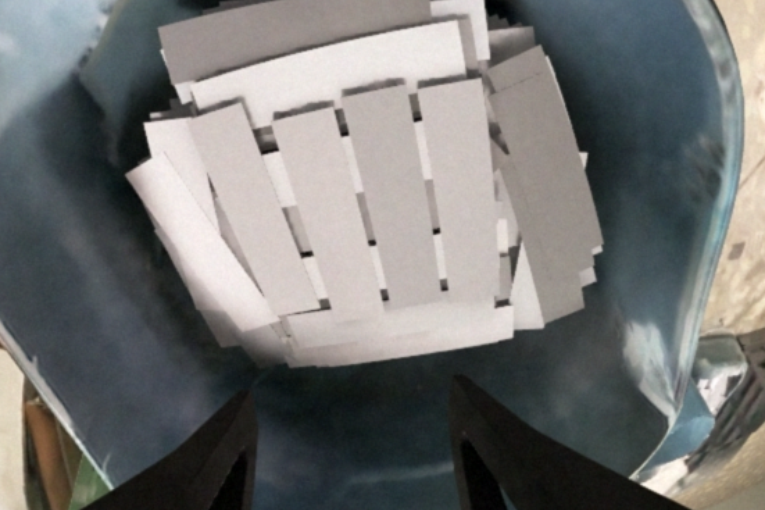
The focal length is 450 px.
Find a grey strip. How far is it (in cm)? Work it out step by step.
Location: (469, 267)
Endpoints: (434, 195), (494, 186)
Apparent size = √((494 − 434)² + (195 − 186)²) = 61 px
True size ≈ 3.7 cm
Distance from the camera = focal length × true size / apparent size = 450 × 3.7 / 61 = 27.3 cm
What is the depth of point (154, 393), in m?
0.268
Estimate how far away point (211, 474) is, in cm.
7.2
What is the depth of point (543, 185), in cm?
26.3
